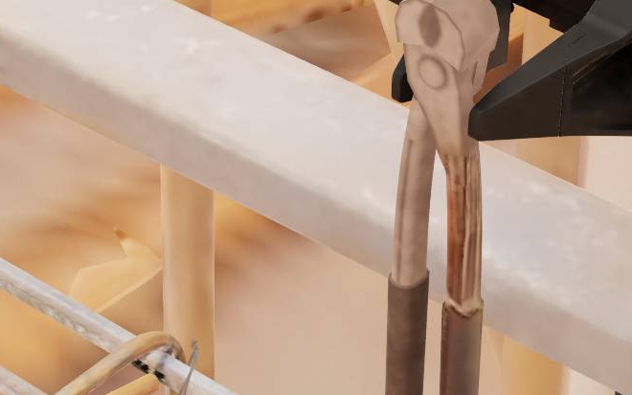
Input: If I'm looking through this camera, how far away is the spot at (597, 62)? (Unit: cm) Just the number.
Output: 83.4
Input: camera to the grey beam at pixel (90, 53) distance pls
(Unit: cm) Just the number.
Output: 145.5
Input: What's the range from the camera to the spot at (43, 76)? (Unit: cm) Just the number.
Output: 146.4
Input: distance camera the rebar cage at pixel (162, 361)
(Unit: cm) Just the number.
Output: 106.2
Input: From where this photo was taken, how far away is the spot at (612, 129)? (Unit: cm) Just the number.
Output: 84.7
